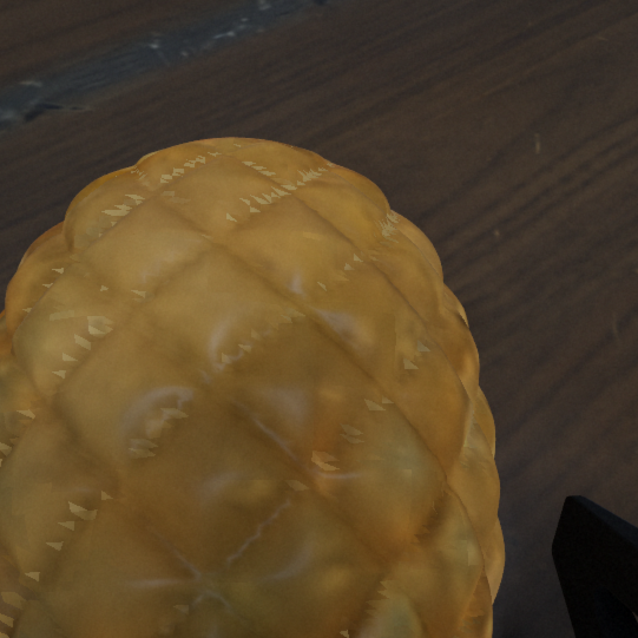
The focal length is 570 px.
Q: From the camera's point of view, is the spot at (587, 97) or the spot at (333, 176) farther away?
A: the spot at (587, 97)
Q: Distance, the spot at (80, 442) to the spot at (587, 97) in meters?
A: 0.213 metres
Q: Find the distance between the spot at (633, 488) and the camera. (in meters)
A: 0.146 metres
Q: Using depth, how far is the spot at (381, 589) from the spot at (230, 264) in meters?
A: 0.040 metres
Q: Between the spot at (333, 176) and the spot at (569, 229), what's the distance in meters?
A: 0.122 metres
